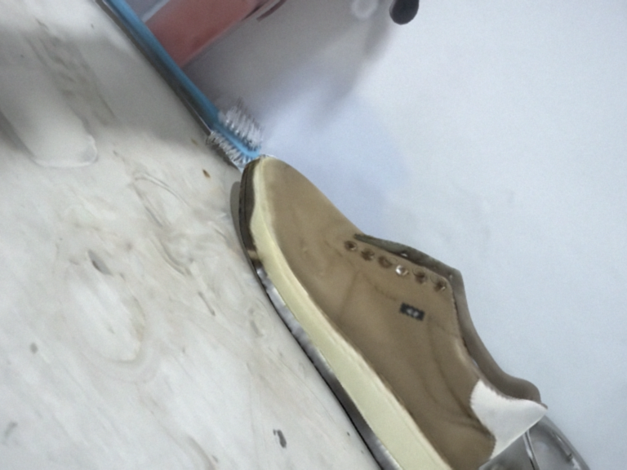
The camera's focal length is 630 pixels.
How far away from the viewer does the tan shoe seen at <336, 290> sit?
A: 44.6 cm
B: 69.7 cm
A

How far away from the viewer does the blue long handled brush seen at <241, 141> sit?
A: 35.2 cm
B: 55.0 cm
B

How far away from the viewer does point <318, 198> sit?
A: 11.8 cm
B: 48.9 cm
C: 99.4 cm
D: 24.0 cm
B

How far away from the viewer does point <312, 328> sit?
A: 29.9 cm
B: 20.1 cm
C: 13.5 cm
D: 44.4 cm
D

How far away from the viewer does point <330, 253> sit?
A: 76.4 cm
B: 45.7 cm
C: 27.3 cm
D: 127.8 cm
B

